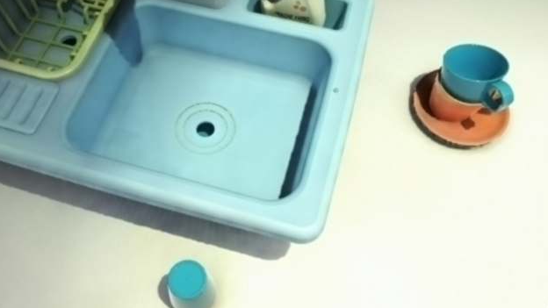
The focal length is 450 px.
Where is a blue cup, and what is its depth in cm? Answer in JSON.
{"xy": [478, 63], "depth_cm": 45.6}
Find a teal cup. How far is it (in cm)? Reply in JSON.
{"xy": [201, 291], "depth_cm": 34.1}
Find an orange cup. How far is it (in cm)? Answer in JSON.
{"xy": [455, 108], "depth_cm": 44.8}
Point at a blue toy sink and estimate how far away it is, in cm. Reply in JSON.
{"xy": [141, 104], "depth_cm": 44.9}
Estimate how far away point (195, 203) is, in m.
0.339
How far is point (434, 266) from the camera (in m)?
0.417
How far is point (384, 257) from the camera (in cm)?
42.0
